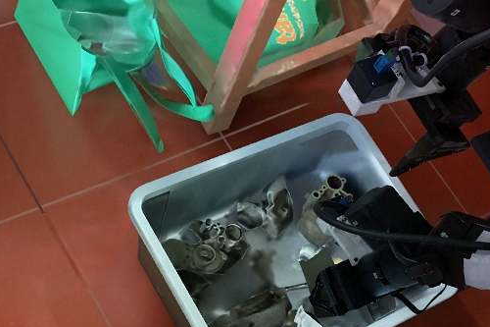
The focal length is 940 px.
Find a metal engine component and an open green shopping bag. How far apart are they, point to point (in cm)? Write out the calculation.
Metal engine component: pixel (265, 205), depth ~ 133.1 cm
Open green shopping bag: pixel (100, 35), depth ~ 135.7 cm
Difference across the image ~ 34.1 cm
Depth difference = 135.7 - 133.1 = 2.6 cm
Straight-line distance = sqrt(difference across the image**2 + depth difference**2) = sqrt(34.1**2 + 2.6**2) = 34.2 cm
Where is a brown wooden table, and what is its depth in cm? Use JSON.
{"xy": [244, 42], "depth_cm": 124.4}
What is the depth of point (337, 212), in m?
1.241
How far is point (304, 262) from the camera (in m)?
1.344
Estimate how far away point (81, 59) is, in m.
1.203
